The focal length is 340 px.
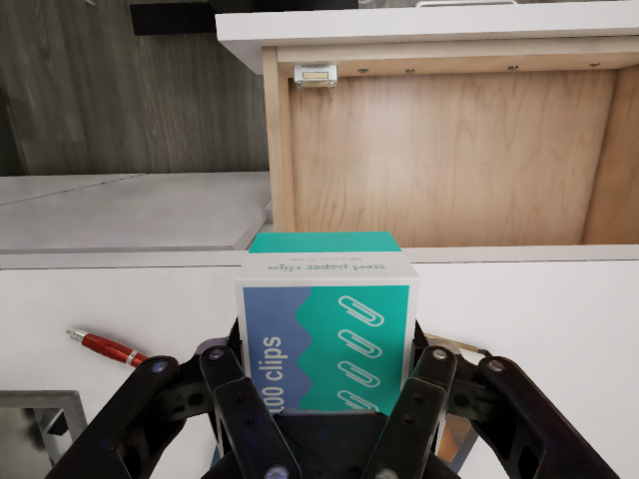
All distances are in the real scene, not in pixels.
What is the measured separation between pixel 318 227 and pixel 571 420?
1.025 ft

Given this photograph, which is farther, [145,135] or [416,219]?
[145,135]

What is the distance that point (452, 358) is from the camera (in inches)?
4.84

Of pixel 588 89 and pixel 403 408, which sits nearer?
pixel 403 408

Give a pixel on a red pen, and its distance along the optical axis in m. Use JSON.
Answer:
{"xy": [100, 342], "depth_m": 0.278}

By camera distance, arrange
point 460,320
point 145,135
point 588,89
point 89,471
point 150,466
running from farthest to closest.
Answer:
point 145,135
point 588,89
point 460,320
point 150,466
point 89,471

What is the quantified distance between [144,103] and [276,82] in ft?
3.119

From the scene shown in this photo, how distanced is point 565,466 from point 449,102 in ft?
1.207

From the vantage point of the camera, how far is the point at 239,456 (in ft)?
0.274

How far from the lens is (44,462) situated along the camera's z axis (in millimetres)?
442

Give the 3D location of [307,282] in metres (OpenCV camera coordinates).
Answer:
(-0.005, 0.016, 0.129)

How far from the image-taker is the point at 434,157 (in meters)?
0.393

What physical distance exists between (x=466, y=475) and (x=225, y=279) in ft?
0.977

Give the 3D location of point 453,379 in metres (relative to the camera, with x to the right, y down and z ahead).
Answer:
(0.048, 0.050, 0.121)

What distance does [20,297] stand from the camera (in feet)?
0.916

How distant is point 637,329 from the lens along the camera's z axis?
0.914ft

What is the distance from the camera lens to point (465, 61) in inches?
12.04

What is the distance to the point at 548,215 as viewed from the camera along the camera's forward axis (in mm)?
411
